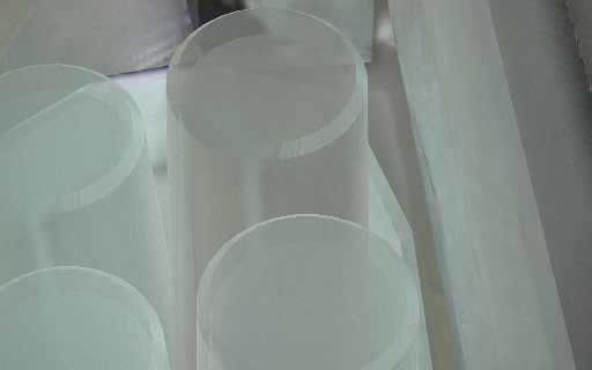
Q1. What's the depth of point 193,17 in this frame? Report lengths in centimeters.
A1. 66.6

Q2. the depth at point 239,2? Report lengths in centimeters.
A2. 63.4

Q3. Point 362,27 from point 125,78, distance? Report lengths in centimeters.
A3. 9.3

Q4. Give the depth of point 404,253 relative to the camera. Report lengths in centimeters.
A4. 57.1

Q5. Give the depth of point 223,0 relative to the camera. Report lengths in centimeters.
A5. 63.3

Q6. What distance is point 125,78 from the camera at? Report lengths in centimeters.
A6. 61.6

Q7. How far is point 404,253 away from point 193,17? Report lengths in centimeters.
A7. 14.7

